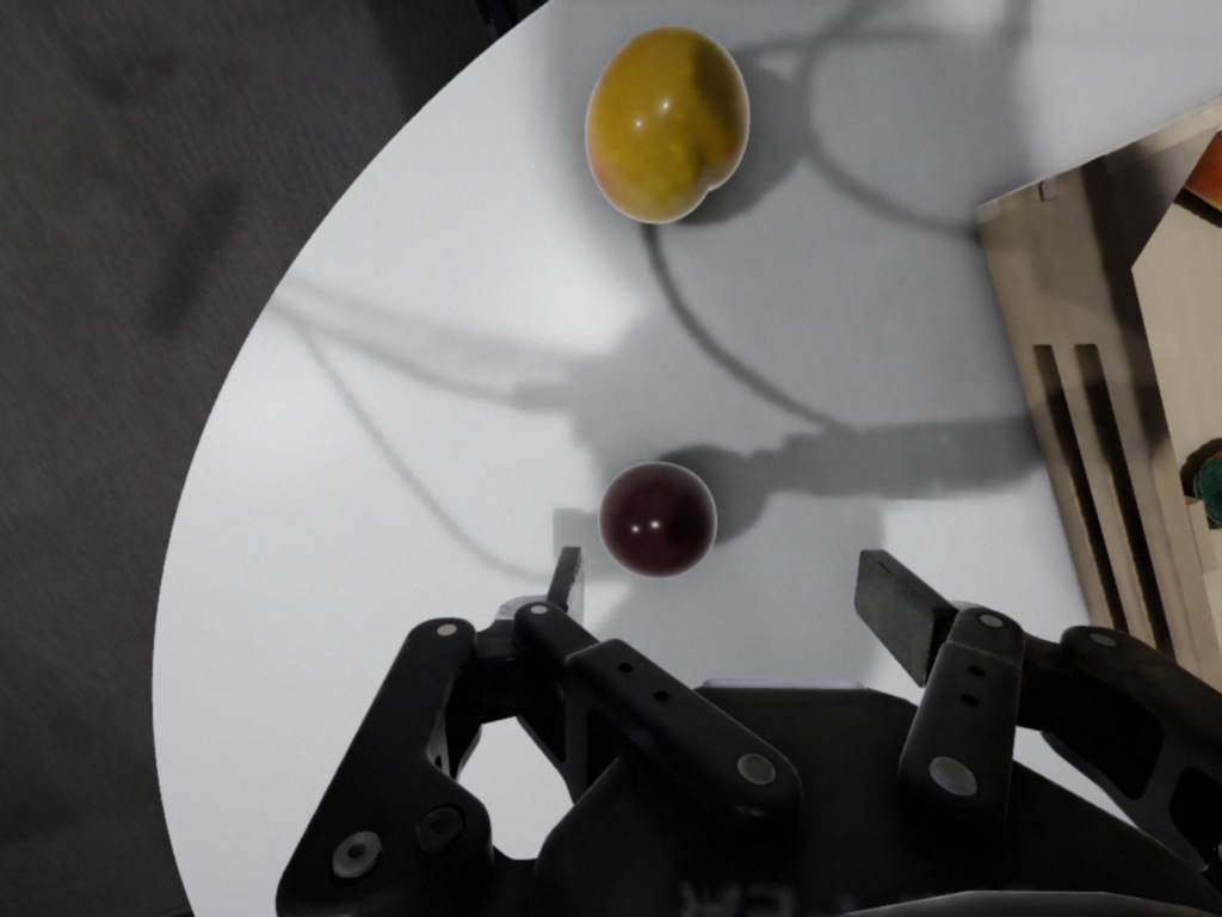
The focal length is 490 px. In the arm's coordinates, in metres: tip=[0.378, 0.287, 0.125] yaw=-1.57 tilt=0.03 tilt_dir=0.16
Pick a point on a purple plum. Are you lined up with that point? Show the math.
Purple plum: pixel (674, 539)
Spot straight below the gripper: (697, 522)
Offset right in the picture: about -0.010 m
Offset up in the picture: about -0.005 m
Picture right, in the arm's axes = (cos(yaw), sin(yaw)) = (cos(-1.57), sin(-1.57)) = (0.001, -1.000)
Picture up, in the arm's axes = (-sin(yaw), cos(yaw)) = (1.000, 0.001)
Move = offset right * picture right + offset up * picture up = -0.010 * (0.001, -1.000) + (-0.005) * (1.000, 0.001) = (-0.005, 0.010) m
Target = tip + move = (0.378, 0.287) + (-0.005, 0.010) = (0.373, 0.297) m
Length of the move = sqrt((-0.005)^2 + 0.010^2) = 0.011 m
Lined up (within 0.02 m)? 0.011 < 0.02, so yes
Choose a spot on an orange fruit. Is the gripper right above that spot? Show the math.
Orange fruit: pixel (674, 146)
Spot straight below the gripper: (697, 522)
Offset right in the picture: about -0.014 m
Offset up in the picture: about 0.136 m
Picture right, in the arm's axes = (cos(yaw), sin(yaw)) = (cos(-1.57), sin(-1.57)) = (0.001, -1.000)
Picture up, in the arm's axes = (-sin(yaw), cos(yaw)) = (1.000, 0.001)
Move = offset right * picture right + offset up * picture up = -0.014 * (0.001, -1.000) + 0.136 * (1.000, 0.001) = (0.136, 0.014) m
Target = tip + move = (0.378, 0.287) + (0.136, 0.014) = (0.514, 0.301) m
Length of the move = sqrt(0.136^2 + 0.014^2) = 0.137 m
Lined up (within 0.02 m)? 0.137 >= 0.02, so no
